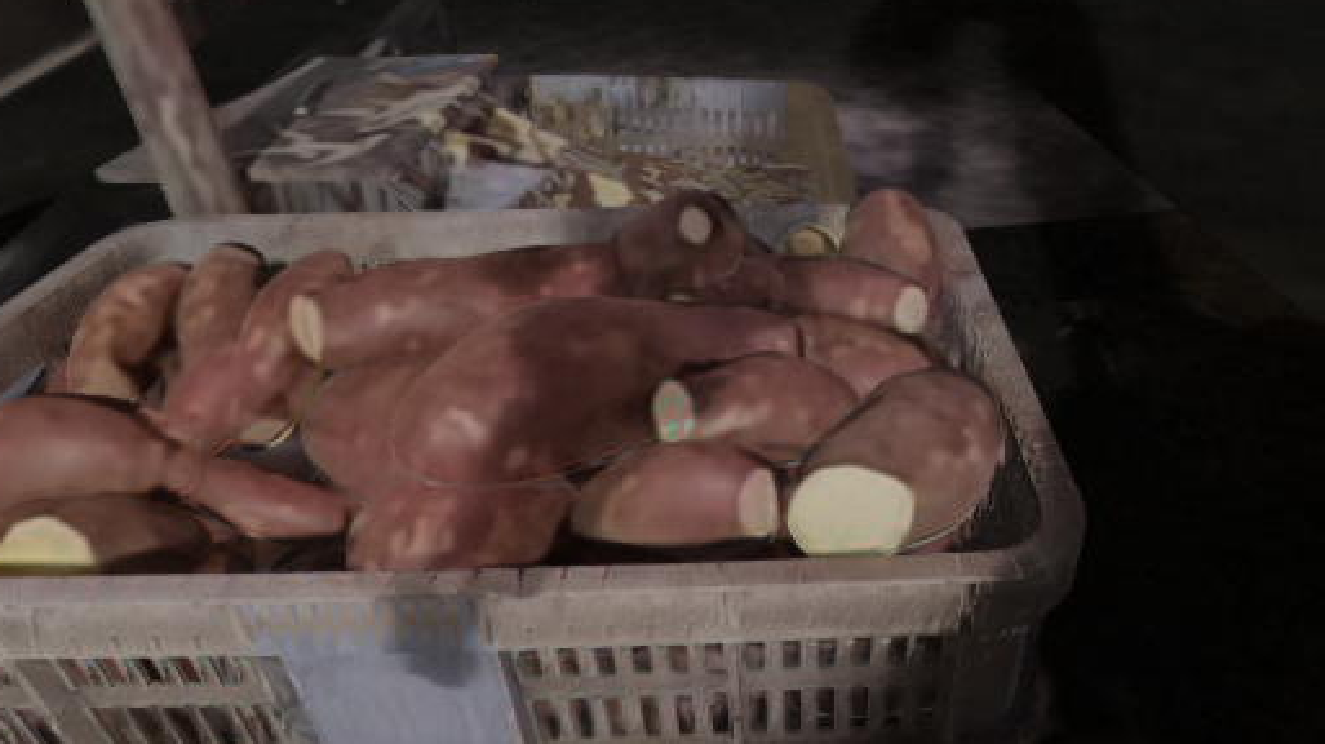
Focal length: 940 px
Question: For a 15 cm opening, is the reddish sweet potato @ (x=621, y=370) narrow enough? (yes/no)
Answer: Yes

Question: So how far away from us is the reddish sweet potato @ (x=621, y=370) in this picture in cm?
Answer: Approximately 36.6 cm

